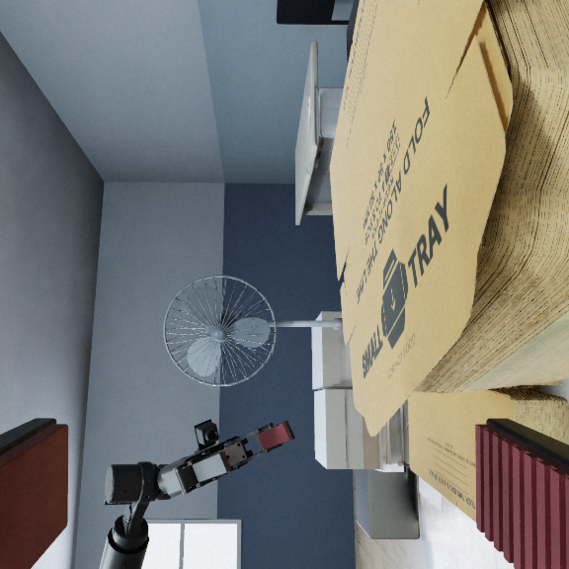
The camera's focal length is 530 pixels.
**In the gripper's own frame, what is the left/right and up/down move toward the brown cardboard blank seen at (439, 167)? A rough figure will do. Say it as you would aloud.**
Five centimetres right; eight centimetres up.

**What's the approach-axis offset to the brown cardboard blank seen at (439, 167) from the fingertips? A rough figure will do. Say it as you would aloud.**
Four centimetres.

**If I wanted my jaws lined up with the spot at pixel (422, 385), how far would I slide sideways? A rough figure will do. Say it as you would aloud.**
Seven centimetres right.

**What depth does the camera see the spot at pixel (422, 385) at? A rough figure will do. Say it as you would aloud.**
Twenty-five centimetres.

